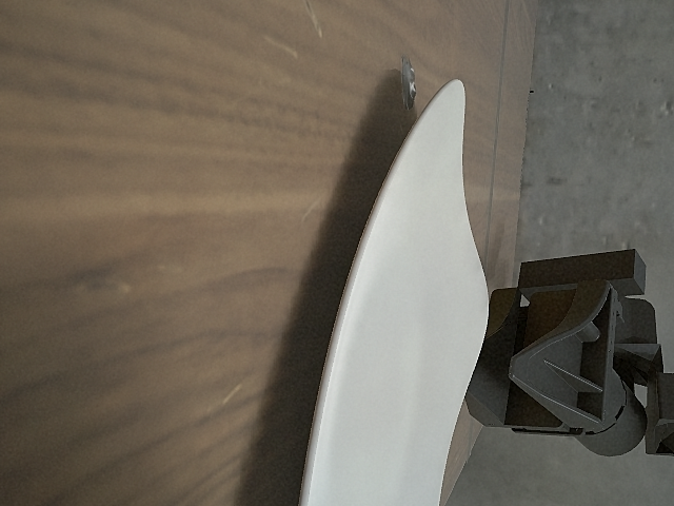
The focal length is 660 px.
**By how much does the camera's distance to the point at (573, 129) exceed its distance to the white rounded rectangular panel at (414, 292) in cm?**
about 41.2 cm

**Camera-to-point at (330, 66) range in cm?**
about 19.3 cm

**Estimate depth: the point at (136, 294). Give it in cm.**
about 11.9 cm

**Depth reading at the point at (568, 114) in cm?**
about 71.2 cm

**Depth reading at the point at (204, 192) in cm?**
about 13.7 cm

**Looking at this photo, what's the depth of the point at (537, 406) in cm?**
about 43.5 cm

